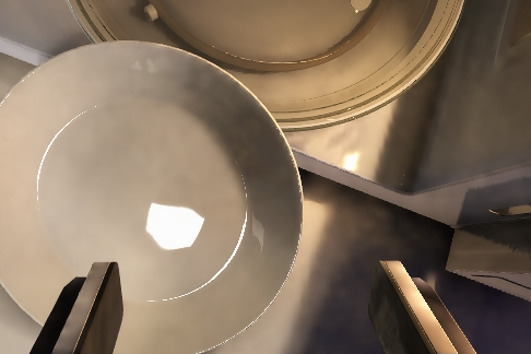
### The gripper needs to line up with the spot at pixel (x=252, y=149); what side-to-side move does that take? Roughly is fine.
Right by 1 centimetre.

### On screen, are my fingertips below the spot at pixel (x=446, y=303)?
No.

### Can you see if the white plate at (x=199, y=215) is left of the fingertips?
Yes.

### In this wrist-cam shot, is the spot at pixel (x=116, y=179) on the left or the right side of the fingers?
Left.

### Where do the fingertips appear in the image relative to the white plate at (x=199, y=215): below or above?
In the image, the fingertips are below the white plate at (x=199, y=215).

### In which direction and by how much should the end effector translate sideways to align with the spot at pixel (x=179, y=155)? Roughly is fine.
Left by 3 centimetres.

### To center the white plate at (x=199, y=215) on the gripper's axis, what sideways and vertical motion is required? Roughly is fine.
You'd move 2 centimetres left and 5 centimetres down.

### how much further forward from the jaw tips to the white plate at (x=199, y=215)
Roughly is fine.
~11 centimetres.

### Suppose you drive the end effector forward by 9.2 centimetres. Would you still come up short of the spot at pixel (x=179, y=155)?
Yes.

